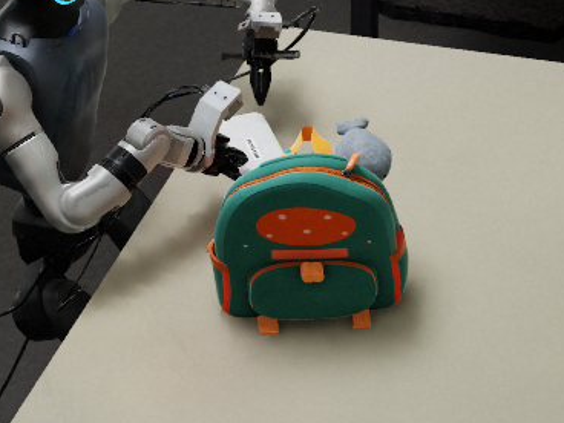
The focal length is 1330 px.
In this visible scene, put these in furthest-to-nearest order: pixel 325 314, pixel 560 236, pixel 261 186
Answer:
1. pixel 560 236
2. pixel 325 314
3. pixel 261 186

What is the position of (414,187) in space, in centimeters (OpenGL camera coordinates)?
(20.5, 3.7, -206.4)

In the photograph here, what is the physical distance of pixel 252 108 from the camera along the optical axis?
2.256 meters

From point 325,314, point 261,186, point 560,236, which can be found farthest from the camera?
point 560,236

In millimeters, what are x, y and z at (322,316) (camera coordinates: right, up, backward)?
(55, -143, -1815)

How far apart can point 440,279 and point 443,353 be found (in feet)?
0.492

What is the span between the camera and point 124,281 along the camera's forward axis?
1.912 meters

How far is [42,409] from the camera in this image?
1.715 metres

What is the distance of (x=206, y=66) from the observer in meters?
3.835

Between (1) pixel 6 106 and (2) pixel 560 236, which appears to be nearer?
(1) pixel 6 106

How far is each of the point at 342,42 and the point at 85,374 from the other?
915mm

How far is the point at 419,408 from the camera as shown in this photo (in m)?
1.696

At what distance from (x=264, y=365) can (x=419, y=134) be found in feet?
1.913

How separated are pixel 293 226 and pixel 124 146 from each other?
0.287 m

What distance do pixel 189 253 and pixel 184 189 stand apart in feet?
0.522

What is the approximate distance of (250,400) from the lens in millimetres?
1716

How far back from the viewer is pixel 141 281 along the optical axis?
191.1cm

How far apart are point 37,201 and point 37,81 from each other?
16.6 centimetres

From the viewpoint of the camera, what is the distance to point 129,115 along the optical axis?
11.969 ft

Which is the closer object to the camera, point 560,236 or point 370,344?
point 370,344

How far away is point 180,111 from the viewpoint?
365.7 cm

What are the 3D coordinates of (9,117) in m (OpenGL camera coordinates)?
(-0.367, 0.127, -1.793)
